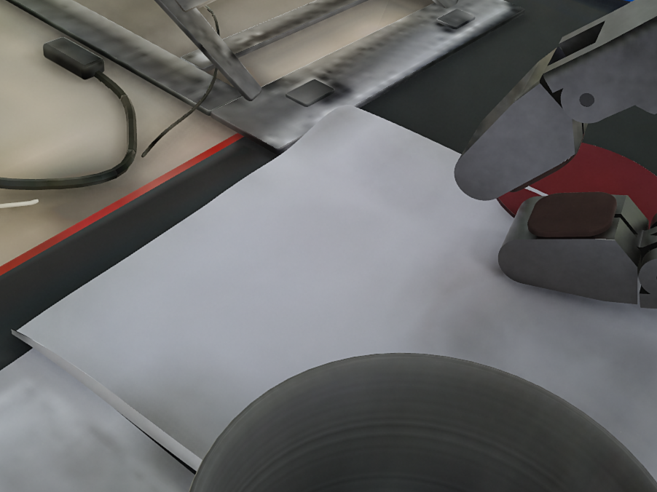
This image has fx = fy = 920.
Q1. Is the spot at pixel x=467, y=41 in excess of 70 cm from the lens? True or false?
A1. false

Q2. Give me the depth of the spot at pixel x=243, y=439.
A2. approx. 16.5 cm

Q3. The grey metal laptop stand at x=416, y=49 is how far from the camera?
A3. approx. 50.3 cm

Q4. What distance separates the spot at pixel x=72, y=229 from the camera?
A4. approx. 35.7 cm

Q5. Camera distance of the spot at pixel x=610, y=153?
A5. approx. 44.5 cm

Q6. camera to the spot at pixel x=619, y=65 distance pls
A6. approx. 29.7 cm

